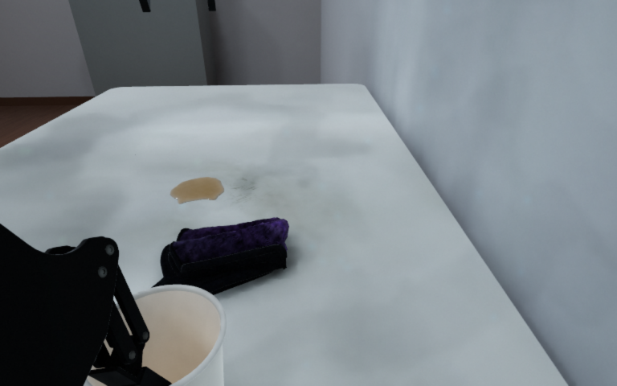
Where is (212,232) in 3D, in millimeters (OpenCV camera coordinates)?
(-95, 39, 367)

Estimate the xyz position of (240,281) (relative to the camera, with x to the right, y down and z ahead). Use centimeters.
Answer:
(-6.0, 7.8, 33.0)

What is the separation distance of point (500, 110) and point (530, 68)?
2.13 inches

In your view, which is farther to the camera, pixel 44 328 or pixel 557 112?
pixel 557 112

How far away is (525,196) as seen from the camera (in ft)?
1.07

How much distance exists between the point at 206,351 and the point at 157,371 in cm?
3.4

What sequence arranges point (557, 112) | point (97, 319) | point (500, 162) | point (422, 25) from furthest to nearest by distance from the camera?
point (422, 25) > point (500, 162) > point (557, 112) > point (97, 319)

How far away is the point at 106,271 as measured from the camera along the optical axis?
6.00 inches

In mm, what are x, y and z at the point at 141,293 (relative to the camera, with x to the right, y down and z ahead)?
(-96, 58, 213)

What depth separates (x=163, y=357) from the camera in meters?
0.23

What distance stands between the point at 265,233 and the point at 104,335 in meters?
0.21

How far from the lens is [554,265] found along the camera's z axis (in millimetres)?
289

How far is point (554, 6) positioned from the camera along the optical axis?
0.28 m

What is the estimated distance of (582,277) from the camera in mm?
260

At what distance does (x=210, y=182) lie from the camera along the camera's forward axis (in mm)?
515

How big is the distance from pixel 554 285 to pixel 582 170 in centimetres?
9.3

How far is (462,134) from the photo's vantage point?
1.478 feet

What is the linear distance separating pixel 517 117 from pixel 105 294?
34.6 cm

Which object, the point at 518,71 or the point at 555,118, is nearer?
the point at 555,118

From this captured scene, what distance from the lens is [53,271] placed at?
13.2cm

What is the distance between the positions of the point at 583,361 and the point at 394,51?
0.65 metres

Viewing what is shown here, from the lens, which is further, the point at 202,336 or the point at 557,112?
the point at 557,112

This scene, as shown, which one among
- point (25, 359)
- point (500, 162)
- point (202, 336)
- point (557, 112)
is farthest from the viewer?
point (500, 162)
